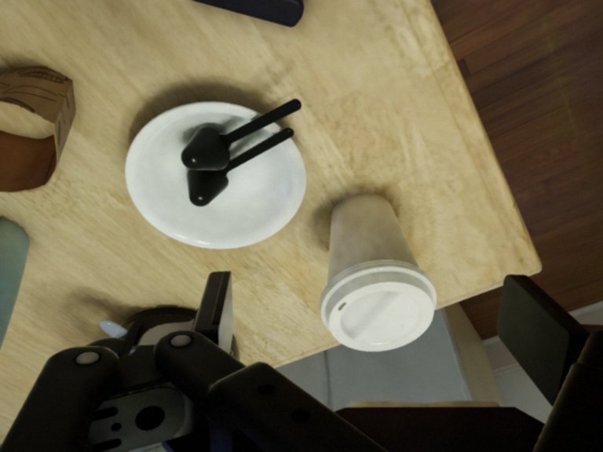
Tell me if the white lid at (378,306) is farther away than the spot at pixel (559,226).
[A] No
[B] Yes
[A] No
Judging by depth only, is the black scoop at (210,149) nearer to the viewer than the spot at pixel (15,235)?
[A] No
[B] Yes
[B] Yes
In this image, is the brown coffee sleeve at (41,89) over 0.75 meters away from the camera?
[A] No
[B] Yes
[A] No
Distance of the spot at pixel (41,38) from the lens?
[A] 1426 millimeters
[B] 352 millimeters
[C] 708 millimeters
[B] 352 millimeters
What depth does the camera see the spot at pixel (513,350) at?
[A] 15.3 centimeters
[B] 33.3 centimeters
[A] 15.3 centimeters
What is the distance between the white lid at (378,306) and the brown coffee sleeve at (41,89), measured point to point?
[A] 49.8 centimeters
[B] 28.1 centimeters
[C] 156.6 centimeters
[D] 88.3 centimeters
[B] 28.1 centimeters
